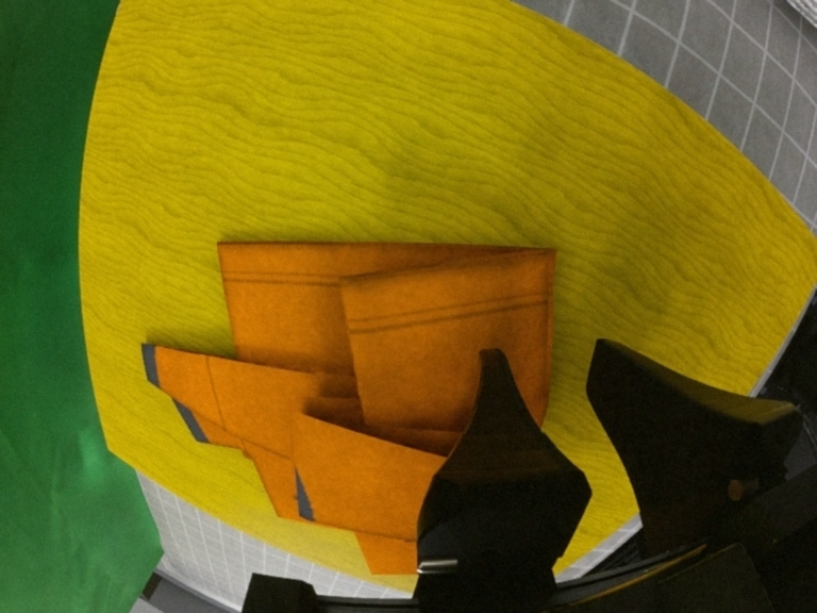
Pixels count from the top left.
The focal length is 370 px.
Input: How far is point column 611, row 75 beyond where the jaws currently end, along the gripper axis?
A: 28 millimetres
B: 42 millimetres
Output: B
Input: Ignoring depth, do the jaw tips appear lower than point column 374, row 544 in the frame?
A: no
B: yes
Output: A
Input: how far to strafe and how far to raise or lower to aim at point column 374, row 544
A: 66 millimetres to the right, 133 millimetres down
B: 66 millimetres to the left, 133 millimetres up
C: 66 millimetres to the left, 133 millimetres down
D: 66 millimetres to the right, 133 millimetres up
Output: C
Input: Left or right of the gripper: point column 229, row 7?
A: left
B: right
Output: A
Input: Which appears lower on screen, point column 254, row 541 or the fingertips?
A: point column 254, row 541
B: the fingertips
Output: A
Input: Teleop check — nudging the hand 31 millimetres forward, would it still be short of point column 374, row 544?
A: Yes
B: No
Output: B
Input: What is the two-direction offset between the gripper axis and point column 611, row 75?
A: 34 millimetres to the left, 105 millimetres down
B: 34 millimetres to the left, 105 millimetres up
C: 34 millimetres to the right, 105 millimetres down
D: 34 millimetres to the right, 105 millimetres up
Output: D
